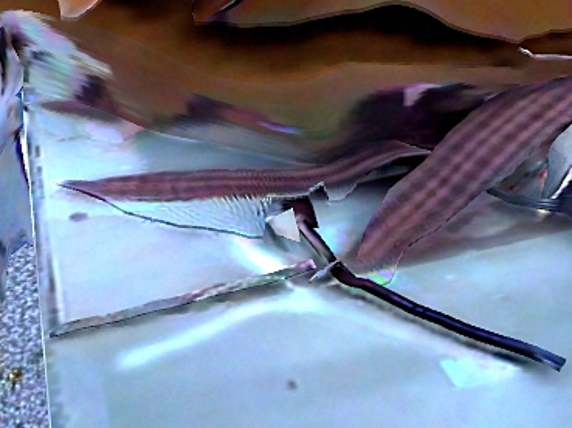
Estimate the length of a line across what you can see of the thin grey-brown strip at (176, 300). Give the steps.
True size ≈ 14.1 cm
Edge pixels: (49, 333), (314, 265)
Apparent size = √((314 - 49)² + (333 - 265)²) = 274 px
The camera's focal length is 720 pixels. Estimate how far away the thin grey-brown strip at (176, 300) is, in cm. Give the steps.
Depth = focal length · true size / apparent size = 720 · 14.1 / 274 = 37.1 cm
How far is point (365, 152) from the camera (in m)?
0.47
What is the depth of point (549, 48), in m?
0.47
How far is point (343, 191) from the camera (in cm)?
44.7
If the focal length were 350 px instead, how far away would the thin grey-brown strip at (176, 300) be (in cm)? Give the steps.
Depth = focal length · true size / apparent size = 350 · 14.1 / 274 = 18.0 cm
